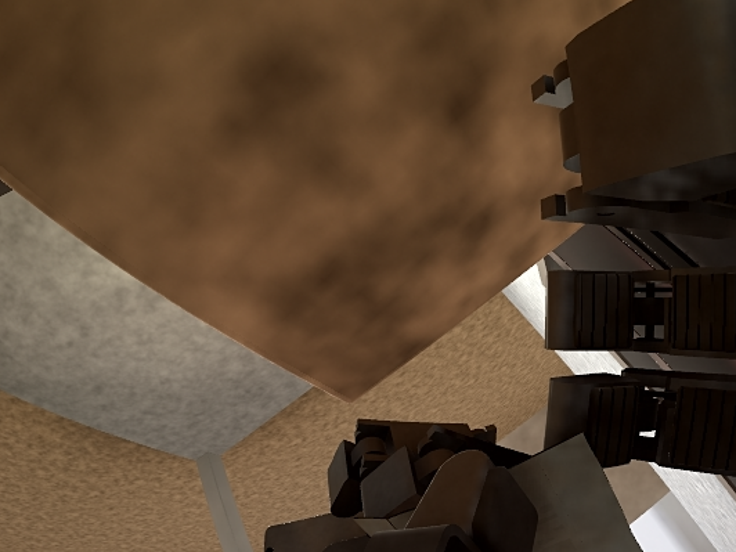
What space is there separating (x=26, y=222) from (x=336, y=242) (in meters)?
1.77

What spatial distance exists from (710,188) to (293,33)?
0.11 metres

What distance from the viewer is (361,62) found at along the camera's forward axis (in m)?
0.13

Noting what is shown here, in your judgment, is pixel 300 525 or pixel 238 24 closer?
pixel 238 24

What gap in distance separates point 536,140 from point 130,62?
16.4 centimetres

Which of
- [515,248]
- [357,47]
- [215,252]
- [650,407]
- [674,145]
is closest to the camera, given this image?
[674,145]

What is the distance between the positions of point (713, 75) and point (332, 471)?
19.0cm

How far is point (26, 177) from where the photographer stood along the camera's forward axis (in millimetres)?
101

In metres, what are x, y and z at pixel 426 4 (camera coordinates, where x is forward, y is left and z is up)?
(0.121, -0.017, 0.088)

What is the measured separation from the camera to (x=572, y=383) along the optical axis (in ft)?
0.30

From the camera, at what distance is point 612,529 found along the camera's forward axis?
0.273 feet

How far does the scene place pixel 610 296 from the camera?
0.346 ft

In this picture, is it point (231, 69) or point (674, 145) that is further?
point (231, 69)

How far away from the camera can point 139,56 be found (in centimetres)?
9.8

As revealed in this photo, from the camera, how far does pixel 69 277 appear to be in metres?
1.56

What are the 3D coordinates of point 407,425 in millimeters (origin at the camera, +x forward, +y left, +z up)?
(179, -16, -64)

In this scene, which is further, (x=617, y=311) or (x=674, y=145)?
(x=617, y=311)

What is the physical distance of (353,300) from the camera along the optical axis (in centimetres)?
19.9

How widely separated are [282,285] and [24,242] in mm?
1811

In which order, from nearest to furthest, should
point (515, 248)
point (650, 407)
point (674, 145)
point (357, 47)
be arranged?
point (674, 145), point (650, 407), point (357, 47), point (515, 248)

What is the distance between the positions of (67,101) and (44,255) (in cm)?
184.1

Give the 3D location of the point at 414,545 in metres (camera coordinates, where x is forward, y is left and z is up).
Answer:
(0.062, -0.007, -0.045)

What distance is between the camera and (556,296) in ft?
0.37
